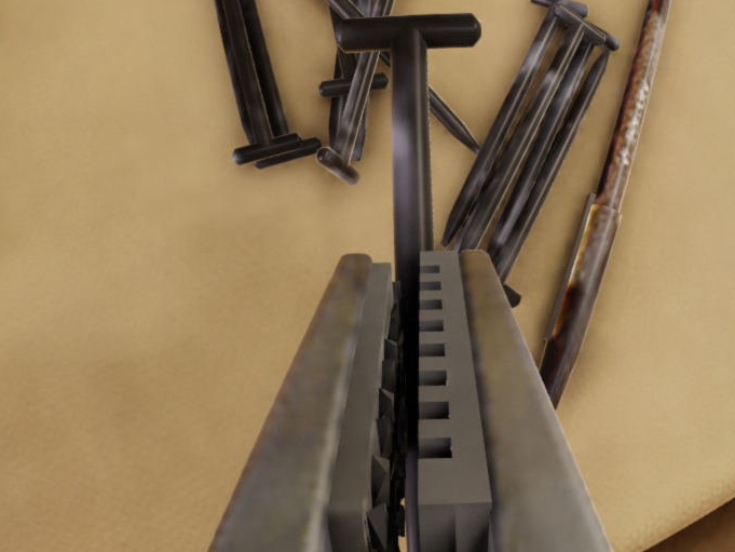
1. how far pixel (158,392) from the long thin rod at (575,314)
[cm]
12
2. What's the camera's distance to the long thin rod at (575,314)? [cm]
17
3. Guess how far pixel (158,392) is from the lens. [cm]
17
4. From where this photo was taken, how far away is pixel (245,186)? [cm]
18
